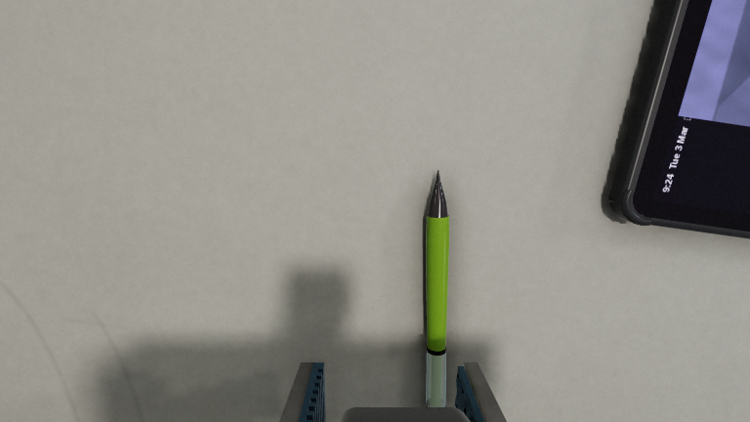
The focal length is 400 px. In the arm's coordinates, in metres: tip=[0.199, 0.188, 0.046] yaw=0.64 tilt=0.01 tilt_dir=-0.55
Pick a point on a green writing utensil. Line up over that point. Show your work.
Green writing utensil: at (434, 328)
Going straight down, the gripper lands at: (386, 343)
Error right in the image: about 0.021 m
Error up in the image: about 0.012 m
Image right, in the arm's axes = (cos(yaw), sin(yaw)) = (cos(0.64), sin(0.64)) = (0.802, 0.597)
Image up, in the arm's axes = (-sin(yaw), cos(yaw)) = (-0.597, 0.802)
Move = error right * image right + error up * image up = 0.021 * (0.802, 0.597) + 0.012 * (-0.597, 0.802) = (0.010, 0.022) m
New position = tip + move = (0.199, 0.188) + (0.010, 0.022) = (0.209, 0.210) m
Distance to move = sqrt(0.010^2 + 0.022^2) = 0.024 m
Lined up already (within 0.02 m)? 0.024 >= 0.02, so no
